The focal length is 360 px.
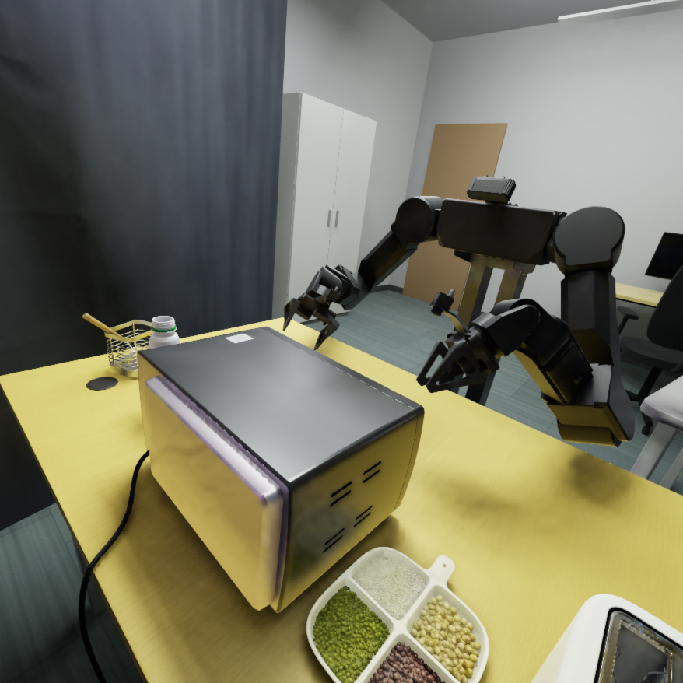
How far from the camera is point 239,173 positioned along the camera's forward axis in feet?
5.92

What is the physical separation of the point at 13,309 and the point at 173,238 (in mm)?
608

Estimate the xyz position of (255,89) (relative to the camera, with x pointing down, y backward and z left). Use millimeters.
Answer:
(-1203, -1770, 411)

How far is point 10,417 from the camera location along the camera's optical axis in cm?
112.0

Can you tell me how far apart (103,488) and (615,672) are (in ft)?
2.04

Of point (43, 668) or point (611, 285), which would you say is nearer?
point (611, 285)

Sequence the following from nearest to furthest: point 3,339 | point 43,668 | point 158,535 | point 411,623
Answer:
point 411,623, point 158,535, point 43,668, point 3,339

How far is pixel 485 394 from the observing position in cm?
111.6

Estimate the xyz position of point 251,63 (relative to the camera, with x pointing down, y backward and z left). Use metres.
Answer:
(-1.278, -1.705, 0.413)

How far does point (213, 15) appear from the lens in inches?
56.85

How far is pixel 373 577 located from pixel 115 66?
1.50 meters

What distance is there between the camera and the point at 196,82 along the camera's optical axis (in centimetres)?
142.6

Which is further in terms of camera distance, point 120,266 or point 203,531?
point 120,266

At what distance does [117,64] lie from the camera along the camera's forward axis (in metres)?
1.12

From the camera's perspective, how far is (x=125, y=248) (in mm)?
1286

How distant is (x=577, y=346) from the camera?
58.8 cm

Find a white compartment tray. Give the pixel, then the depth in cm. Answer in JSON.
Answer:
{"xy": [397, 628], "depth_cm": 37.7}

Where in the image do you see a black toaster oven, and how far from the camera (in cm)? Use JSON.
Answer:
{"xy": [338, 461], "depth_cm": 35.3}

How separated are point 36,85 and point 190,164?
21.77 inches
